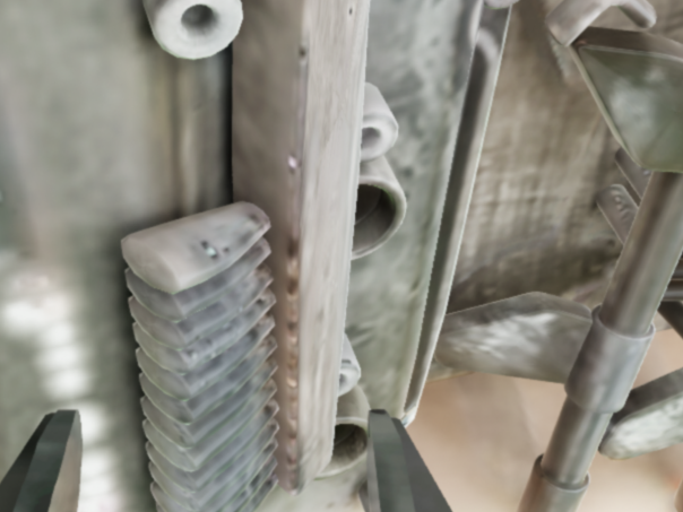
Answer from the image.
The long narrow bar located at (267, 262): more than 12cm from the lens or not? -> Yes
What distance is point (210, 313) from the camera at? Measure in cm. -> About 17.1cm
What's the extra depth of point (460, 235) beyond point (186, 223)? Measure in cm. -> About 10.3cm
